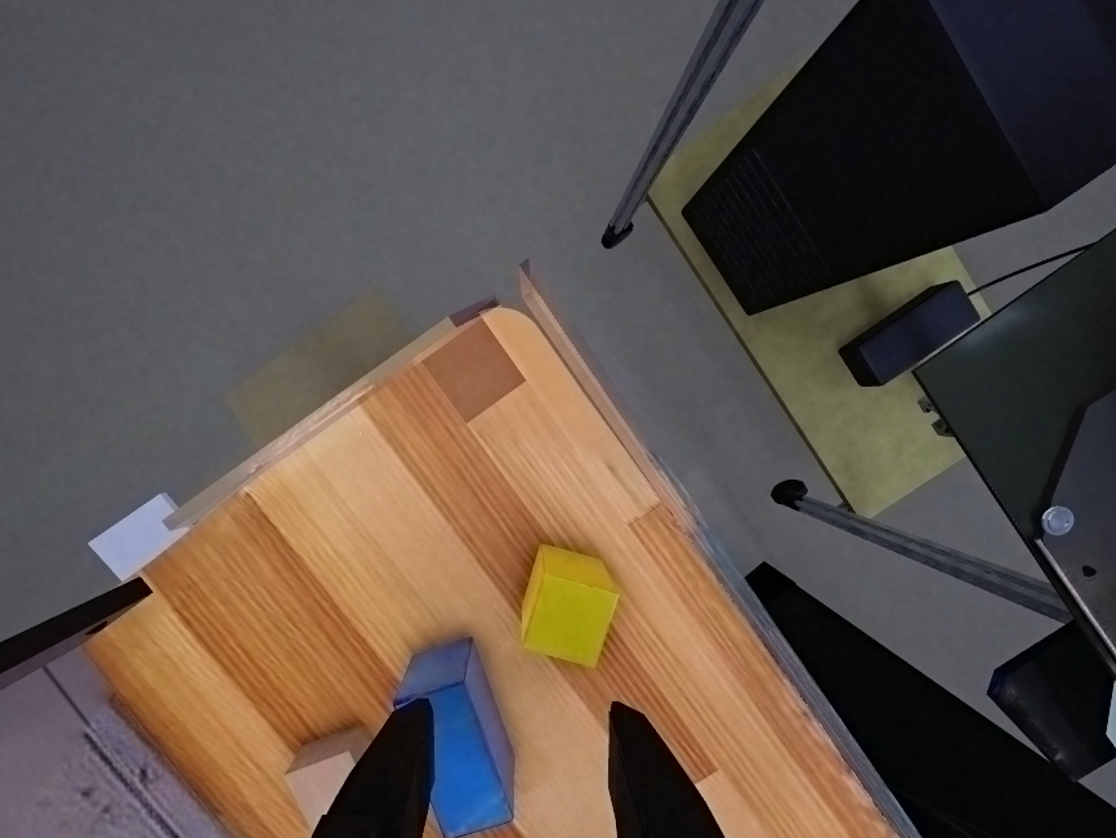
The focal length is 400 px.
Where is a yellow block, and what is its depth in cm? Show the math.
Pixel: (568, 589)
Edges: (554, 657), (583, 554)
Apparent size = sqrt((583 - 554)**2 + (657 - 554)**2) = 107 px
True size ~ 4.0 cm
Depth = focal length * true size / apparent size = 400 * 4.0 / 107 = 15.0 cm
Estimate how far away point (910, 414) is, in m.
0.528
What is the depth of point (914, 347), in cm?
48.4
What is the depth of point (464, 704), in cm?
14.7
